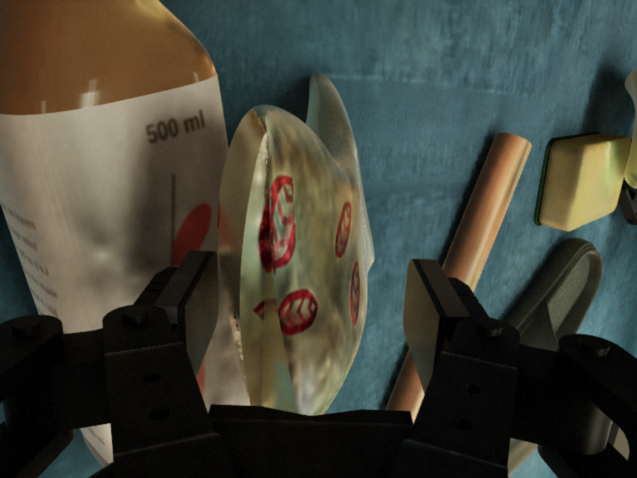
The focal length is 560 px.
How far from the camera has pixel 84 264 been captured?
0.15 metres

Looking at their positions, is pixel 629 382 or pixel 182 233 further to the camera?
pixel 182 233

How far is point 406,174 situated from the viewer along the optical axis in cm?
32.8

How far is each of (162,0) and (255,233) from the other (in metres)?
0.12

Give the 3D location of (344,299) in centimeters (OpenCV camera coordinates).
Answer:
(0.7, 1.7, 15.6)

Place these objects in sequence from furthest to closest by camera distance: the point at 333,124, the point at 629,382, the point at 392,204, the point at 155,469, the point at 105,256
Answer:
the point at 392,204 > the point at 333,124 > the point at 105,256 > the point at 629,382 > the point at 155,469

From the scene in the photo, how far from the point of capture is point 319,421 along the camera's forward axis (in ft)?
0.27

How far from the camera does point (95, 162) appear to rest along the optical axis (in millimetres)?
138

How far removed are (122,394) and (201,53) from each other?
0.346 feet

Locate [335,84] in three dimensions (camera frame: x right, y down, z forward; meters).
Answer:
(0.008, -0.073, 0.268)

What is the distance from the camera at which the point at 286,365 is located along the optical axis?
12.5cm

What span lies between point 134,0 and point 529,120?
1.117 ft

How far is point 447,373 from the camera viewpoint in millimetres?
86

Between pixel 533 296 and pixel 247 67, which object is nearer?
pixel 247 67

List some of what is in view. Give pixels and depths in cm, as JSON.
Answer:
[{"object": "stick", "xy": [470, 260], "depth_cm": 36.6}, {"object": "gold packet", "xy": [293, 183], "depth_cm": 12.6}, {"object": "yellow sponge", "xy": [599, 159], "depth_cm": 45.4}]

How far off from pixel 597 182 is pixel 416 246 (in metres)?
0.20

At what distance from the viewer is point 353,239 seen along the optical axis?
6.58 inches

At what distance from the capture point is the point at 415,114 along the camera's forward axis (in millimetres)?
319
